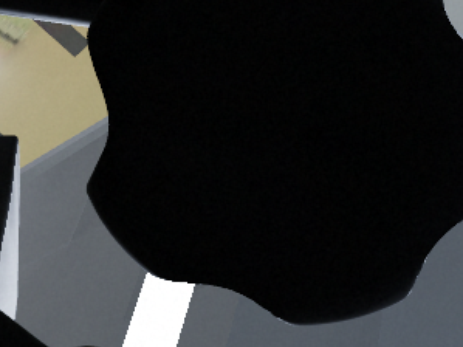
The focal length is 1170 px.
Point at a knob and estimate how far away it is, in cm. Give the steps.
Location: (310, 85)
Edges: (111, 233), (445, 10)
Apparent size = √((445 - 111)² + (233 - 10)²) = 402 px
True size ≈ 6.5 cm
Distance from the camera = focal length · true size / apparent size = 1170 · 6.5 / 402 = 18.9 cm
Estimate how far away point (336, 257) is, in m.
0.192
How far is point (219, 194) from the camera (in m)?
0.191
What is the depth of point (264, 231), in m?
0.192
